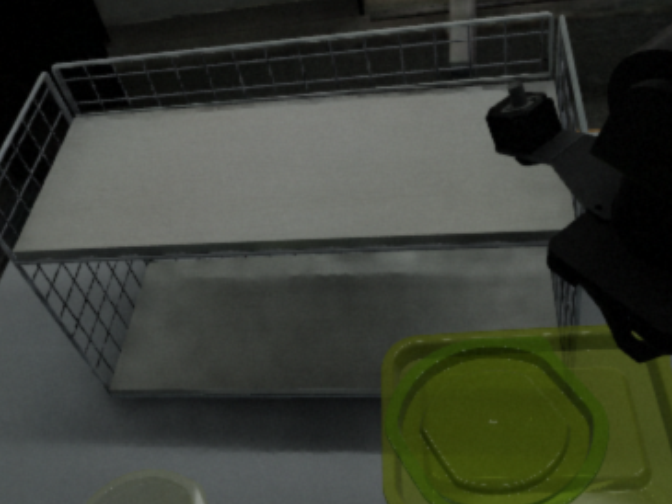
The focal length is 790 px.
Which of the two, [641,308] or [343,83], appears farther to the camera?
[343,83]

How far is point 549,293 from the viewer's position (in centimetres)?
68.3

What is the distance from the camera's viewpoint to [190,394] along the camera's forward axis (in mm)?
683

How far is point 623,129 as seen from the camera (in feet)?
0.959

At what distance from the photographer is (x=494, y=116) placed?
0.396 m

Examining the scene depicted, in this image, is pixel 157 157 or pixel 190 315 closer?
pixel 157 157

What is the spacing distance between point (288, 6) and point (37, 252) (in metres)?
1.748

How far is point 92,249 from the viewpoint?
54.4 cm

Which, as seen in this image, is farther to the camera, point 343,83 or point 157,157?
point 343,83

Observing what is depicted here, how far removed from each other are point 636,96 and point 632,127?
0.014m

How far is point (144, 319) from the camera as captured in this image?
2.417ft

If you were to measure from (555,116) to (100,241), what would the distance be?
12.53 inches

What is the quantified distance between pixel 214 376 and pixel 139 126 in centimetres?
22.3

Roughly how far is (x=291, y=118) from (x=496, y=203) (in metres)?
0.177

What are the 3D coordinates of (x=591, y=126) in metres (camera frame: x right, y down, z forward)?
(0.550, -0.273, 1.732)

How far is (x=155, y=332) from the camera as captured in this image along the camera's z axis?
0.724 m

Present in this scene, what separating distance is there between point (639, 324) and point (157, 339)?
1.585 ft

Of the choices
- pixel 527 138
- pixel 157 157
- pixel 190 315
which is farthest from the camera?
pixel 190 315

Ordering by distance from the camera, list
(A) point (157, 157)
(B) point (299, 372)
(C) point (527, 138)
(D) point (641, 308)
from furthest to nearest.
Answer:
(B) point (299, 372) > (A) point (157, 157) > (C) point (527, 138) > (D) point (641, 308)

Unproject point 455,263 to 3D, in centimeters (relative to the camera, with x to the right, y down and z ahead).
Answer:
(10.7, 1.0, 72.0)

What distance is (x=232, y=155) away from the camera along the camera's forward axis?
58.1cm

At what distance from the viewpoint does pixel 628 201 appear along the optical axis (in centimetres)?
33.3

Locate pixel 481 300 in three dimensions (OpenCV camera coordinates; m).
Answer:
(0.124, 0.041, 0.688)
